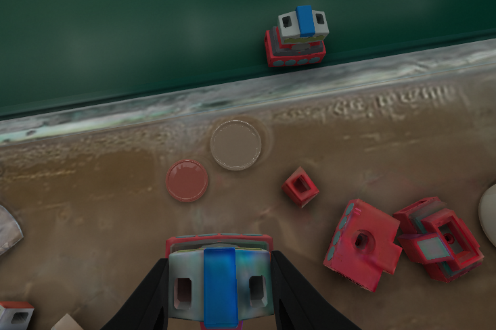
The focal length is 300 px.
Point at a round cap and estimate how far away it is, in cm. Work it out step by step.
Pixel: (241, 138)
Opposite edges: (210, 145), (261, 145)
Span in the image = 261 − 210 = 51 px
Real span ≈ 3.9 cm
Depth = focal length × real span / span in the image = 300 × 3.9 / 51 = 22.9 cm
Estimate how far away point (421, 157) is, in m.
0.238
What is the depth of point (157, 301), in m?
0.088
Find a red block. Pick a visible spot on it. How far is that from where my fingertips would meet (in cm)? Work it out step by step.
Where the fingertips would meet: at (219, 268), depth ≈ 10.9 cm
Red block: at (365, 230), depth ≈ 19.4 cm
Ahead = object depth − fingertip depth = 19.4 − 10.9 = 8.5 cm
Right of the fingertips ≈ 9.5 cm
Down from the fingertips ≈ 1.7 cm
Total distance = √(ahead² + right² + down²) = √(8.5² + 9.5² + 1.7²) = 12.9 cm
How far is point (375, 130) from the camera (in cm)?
24.5
